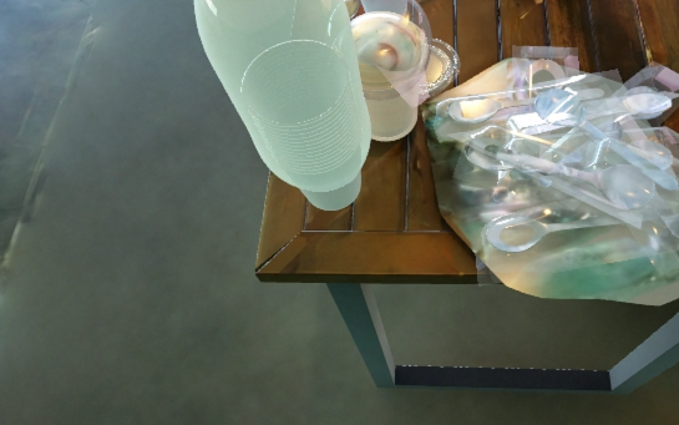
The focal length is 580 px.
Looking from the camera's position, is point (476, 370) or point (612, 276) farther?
point (476, 370)

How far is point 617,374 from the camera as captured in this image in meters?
1.064

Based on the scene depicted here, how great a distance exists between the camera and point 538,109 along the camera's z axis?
22.45 inches

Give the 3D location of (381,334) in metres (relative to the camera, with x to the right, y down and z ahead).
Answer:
(0.070, 0.195, 0.920)

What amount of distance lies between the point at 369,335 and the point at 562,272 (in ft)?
1.341

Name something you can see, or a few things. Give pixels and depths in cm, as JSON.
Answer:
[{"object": "wrapped spoon", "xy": [536, 151], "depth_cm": 53.8}]

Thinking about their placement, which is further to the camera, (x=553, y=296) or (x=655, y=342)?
(x=655, y=342)

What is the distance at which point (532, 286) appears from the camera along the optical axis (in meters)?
0.503

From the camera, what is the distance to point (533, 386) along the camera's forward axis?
1125 mm

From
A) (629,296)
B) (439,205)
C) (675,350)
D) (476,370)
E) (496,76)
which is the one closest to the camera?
(629,296)

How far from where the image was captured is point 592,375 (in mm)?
1116

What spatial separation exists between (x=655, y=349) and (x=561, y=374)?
28.4cm

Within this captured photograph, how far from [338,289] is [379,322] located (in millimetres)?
217

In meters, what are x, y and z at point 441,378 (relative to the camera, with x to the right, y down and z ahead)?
(0.211, 0.339, 1.163)

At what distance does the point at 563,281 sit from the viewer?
0.500 m

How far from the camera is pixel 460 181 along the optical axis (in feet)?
1.843

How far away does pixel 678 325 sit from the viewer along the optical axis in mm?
787

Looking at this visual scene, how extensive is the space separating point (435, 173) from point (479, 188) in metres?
0.046
